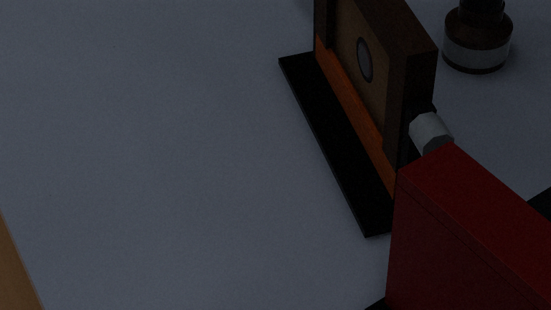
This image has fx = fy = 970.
Depth of the wooden strip at (336,75) from the viewer? -> About 70.3 centimeters.
Find the distance between the round container at (476,49) and the camera. -> About 73.3 centimeters.
Estimate depth: the spot at (403,245). -> About 54.1 centimeters.
Under 30 centimeters from the camera, the spot at (46,154)? True or false? -> False.
Would the spot at (102,62) be farther from the viewpoint than the spot at (241,252)? True or false? -> True.
Does the spot at (232,77) lie beyond 100 centimeters of the camera? True or false? -> False.
Please report the distance between the lens and the spot at (260,231). -> About 64.0 centimeters.
